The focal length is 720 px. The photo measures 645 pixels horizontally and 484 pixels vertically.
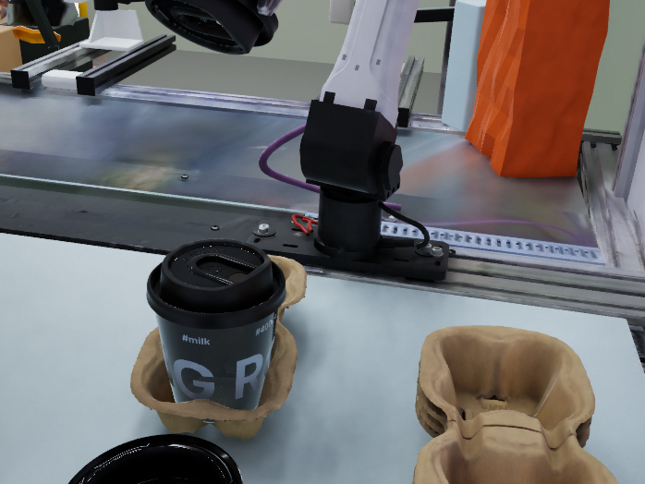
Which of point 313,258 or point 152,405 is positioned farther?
point 313,258

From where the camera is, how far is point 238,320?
441 mm

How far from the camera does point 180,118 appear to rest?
1118 mm

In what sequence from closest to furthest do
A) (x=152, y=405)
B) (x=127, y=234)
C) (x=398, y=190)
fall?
(x=152, y=405) < (x=127, y=234) < (x=398, y=190)

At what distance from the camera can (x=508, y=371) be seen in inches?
19.84

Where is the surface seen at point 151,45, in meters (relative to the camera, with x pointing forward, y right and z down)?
(1.365, -0.326, -0.373)

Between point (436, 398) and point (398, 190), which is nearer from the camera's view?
point (436, 398)

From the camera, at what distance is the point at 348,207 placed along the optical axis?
0.679 m

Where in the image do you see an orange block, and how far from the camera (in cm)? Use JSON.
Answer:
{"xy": [538, 113], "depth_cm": 91.4}

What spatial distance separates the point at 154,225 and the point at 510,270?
0.372m

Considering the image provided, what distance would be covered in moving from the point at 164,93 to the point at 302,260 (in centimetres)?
60.9

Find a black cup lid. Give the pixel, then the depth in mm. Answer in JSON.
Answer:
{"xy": [178, 288], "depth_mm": 444}

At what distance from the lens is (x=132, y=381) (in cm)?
47.7

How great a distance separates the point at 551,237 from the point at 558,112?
0.686 feet

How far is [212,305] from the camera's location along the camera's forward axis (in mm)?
442

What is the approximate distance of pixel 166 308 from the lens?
44.2 cm

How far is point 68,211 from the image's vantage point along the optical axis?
794 millimetres

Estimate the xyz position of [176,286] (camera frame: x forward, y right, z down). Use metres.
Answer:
(0.445, -0.090, 0.027)

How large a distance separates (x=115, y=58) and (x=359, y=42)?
74.9cm
